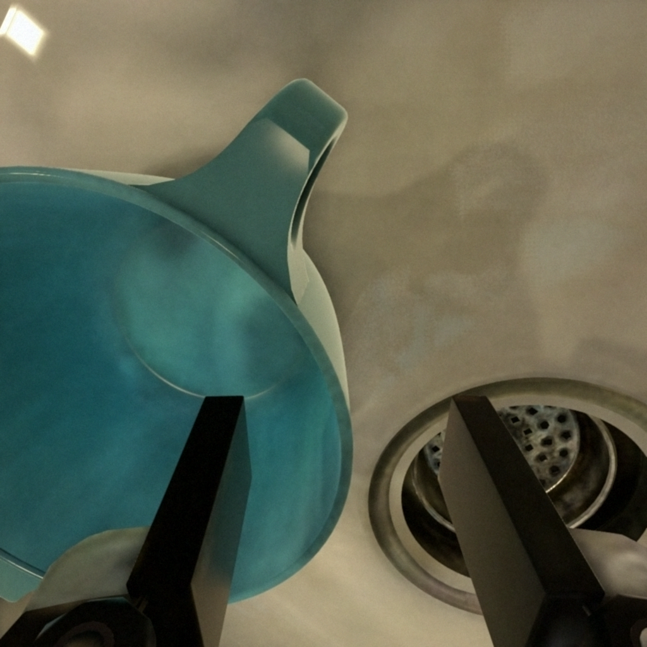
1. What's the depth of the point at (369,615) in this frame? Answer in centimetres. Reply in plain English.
Maybe 18.5 centimeters.
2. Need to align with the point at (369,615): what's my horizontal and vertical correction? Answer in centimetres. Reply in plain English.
Just 1.5 centimeters to the right and 13.7 centimeters down.
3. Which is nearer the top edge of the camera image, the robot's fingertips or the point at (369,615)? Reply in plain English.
The robot's fingertips are closer to the top edge than the point at (369,615).
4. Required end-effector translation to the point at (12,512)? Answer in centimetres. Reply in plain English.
The fingertips need to go 8.1 centimeters to the left, 3.1 centimeters down and 0.7 centimeters forward.
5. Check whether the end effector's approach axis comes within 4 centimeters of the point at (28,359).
no
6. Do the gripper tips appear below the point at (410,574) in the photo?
No.
